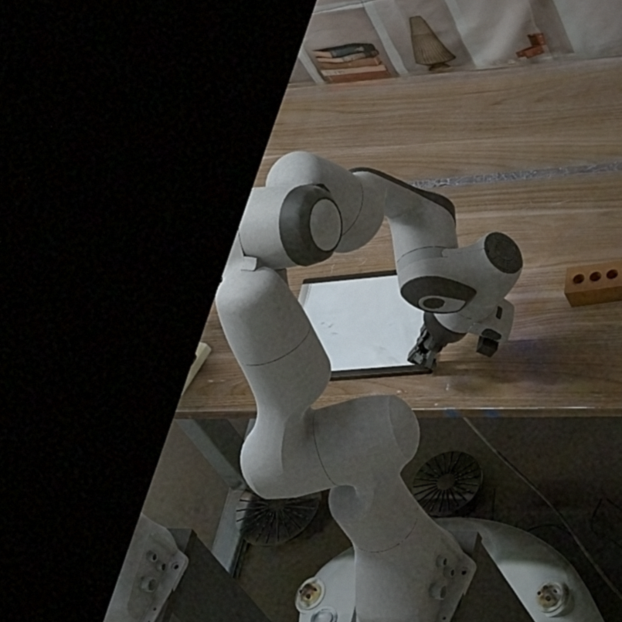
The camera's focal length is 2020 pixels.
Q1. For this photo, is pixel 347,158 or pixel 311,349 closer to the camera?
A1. pixel 311,349

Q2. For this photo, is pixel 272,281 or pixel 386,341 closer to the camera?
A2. pixel 272,281

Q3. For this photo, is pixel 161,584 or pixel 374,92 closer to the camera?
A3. pixel 161,584

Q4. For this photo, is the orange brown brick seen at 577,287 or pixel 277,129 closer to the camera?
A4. orange brown brick seen at 577,287

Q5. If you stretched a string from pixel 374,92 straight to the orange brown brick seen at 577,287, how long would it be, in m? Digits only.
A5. 0.72

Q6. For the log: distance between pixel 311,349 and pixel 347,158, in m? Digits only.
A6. 1.04

